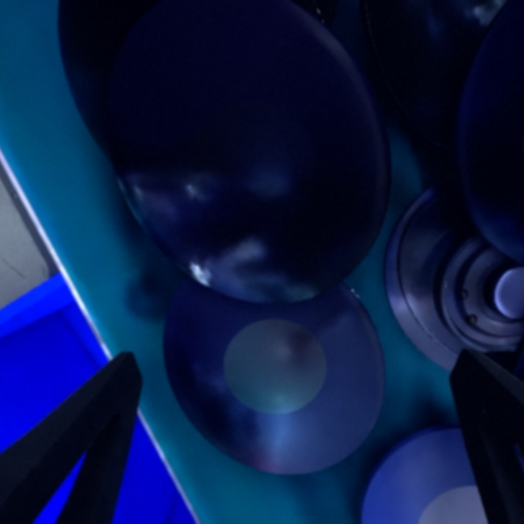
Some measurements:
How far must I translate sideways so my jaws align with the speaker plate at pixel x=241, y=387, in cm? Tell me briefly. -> Best guess: 1.6 cm to the left.
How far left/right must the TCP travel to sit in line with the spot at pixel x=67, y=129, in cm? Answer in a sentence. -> My estimate is 7.2 cm to the left.
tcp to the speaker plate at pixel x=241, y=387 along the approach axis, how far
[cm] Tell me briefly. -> 0.6 cm ahead.
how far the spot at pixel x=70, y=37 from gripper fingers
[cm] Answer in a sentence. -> That's about 10.1 cm.
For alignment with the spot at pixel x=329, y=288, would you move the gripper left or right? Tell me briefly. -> Hmm, right.
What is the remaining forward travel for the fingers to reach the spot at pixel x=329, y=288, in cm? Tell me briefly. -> Roughly 1.7 cm ahead of the tips.
